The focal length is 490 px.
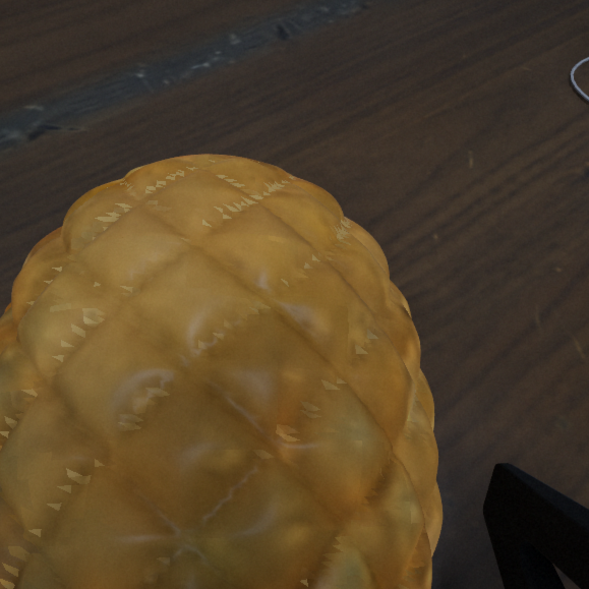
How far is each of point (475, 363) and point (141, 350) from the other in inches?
4.90

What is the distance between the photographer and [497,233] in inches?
7.21

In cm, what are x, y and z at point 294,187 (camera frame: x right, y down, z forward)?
(0.0, -1.9, 8.7)

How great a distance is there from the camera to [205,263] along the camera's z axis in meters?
0.068

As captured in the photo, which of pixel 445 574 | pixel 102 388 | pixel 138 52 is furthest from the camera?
pixel 138 52

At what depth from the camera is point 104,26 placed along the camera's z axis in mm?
216

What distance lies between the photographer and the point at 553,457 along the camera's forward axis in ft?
0.481

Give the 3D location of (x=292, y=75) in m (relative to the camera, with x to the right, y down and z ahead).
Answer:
(-0.001, -0.094, 0.212)

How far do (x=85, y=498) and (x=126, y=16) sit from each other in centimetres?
22.7

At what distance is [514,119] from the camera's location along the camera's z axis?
0.212 m

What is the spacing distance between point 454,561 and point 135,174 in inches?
4.93

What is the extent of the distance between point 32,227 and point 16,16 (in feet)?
0.374

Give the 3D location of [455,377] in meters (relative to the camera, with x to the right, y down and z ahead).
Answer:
(0.051, 0.026, 0.155)

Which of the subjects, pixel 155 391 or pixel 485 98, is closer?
pixel 155 391

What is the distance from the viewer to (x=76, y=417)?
61 mm

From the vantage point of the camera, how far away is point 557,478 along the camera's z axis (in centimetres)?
14.4

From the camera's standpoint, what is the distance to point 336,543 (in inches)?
2.40

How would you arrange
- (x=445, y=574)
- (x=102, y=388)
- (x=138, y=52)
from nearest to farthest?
(x=102, y=388) < (x=445, y=574) < (x=138, y=52)

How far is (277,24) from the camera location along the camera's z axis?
227mm

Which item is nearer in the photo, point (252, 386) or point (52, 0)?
point (252, 386)

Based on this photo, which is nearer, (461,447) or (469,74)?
(461,447)

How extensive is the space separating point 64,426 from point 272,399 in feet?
0.087
